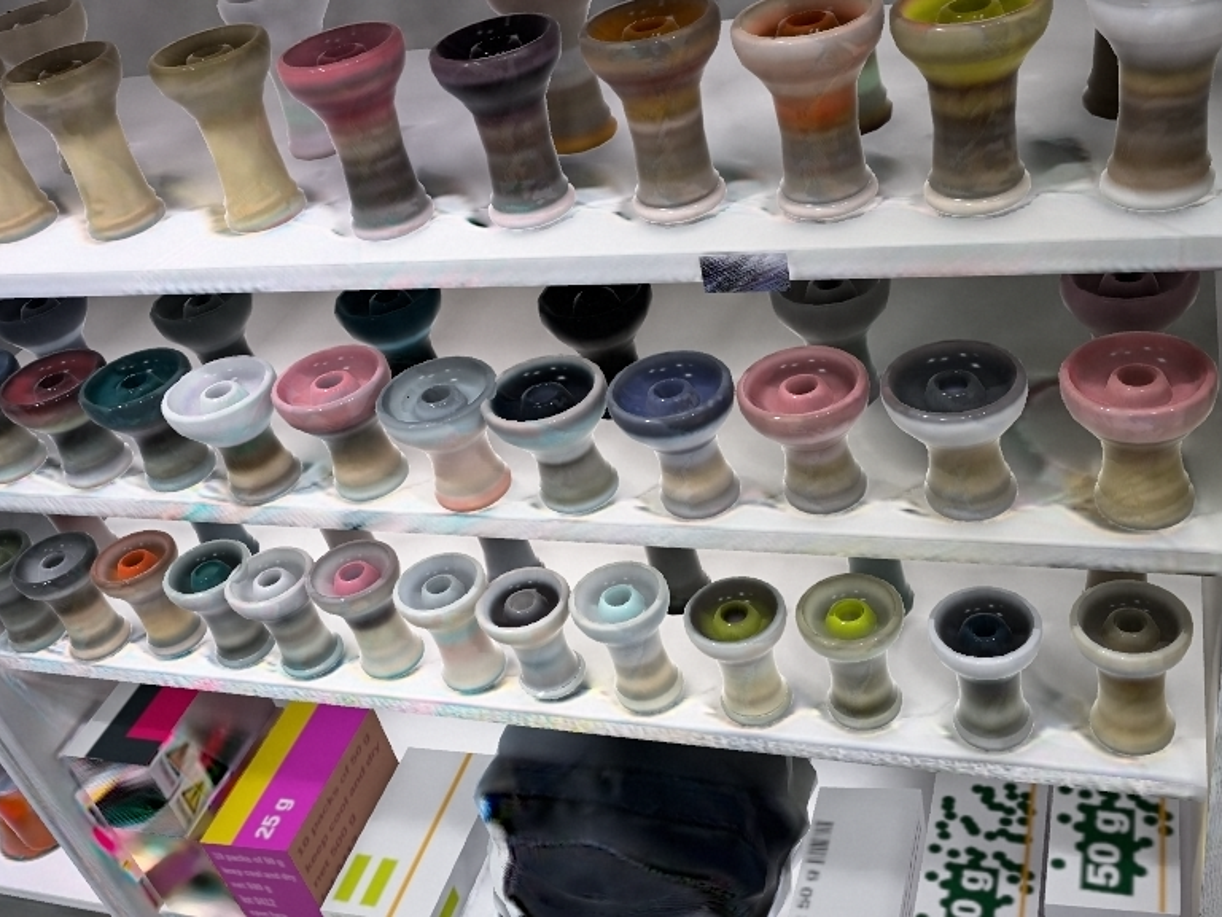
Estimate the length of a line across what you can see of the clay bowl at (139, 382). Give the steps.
Real size: about 8.4 cm
Opposite edges: (127, 355), (166, 493)
Apparent size = sqrt((166 - 127)^2 + (493 - 355)^2) = 143 px
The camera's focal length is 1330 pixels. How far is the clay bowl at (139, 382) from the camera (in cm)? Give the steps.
Distance from the camera = focal length * real size / apparent size = 1330 * 8.4 / 143 = 78.1 cm
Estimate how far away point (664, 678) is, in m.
0.778
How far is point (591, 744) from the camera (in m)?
0.981
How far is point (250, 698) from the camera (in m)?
1.109
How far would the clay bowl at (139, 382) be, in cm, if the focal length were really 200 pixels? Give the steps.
Distance from the camera = focal length * real size / apparent size = 200 * 8.4 / 143 = 11.7 cm
